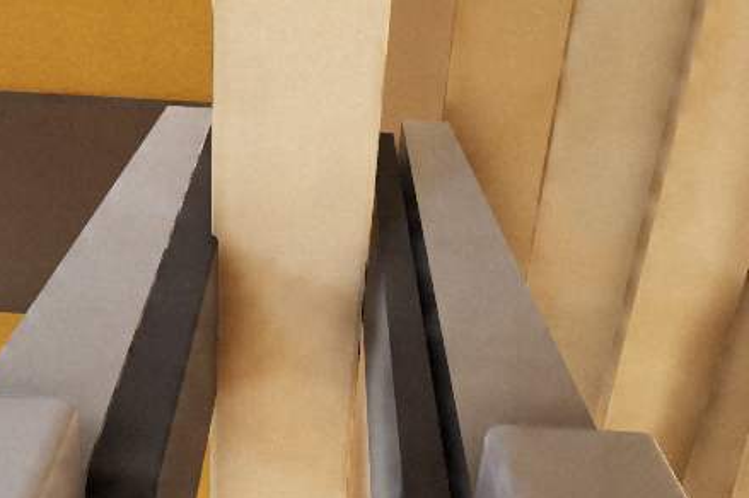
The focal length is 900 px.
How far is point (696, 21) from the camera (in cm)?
7.9
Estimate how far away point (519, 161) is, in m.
0.087
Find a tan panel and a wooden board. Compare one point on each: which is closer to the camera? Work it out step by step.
Tan panel: at (270, 140), depth: about 5.5 cm
Wooden board: at (604, 106), depth: about 8.4 cm
Compare the depths: 5.5 < 8.4
Answer: tan panel
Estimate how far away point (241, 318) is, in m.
0.061
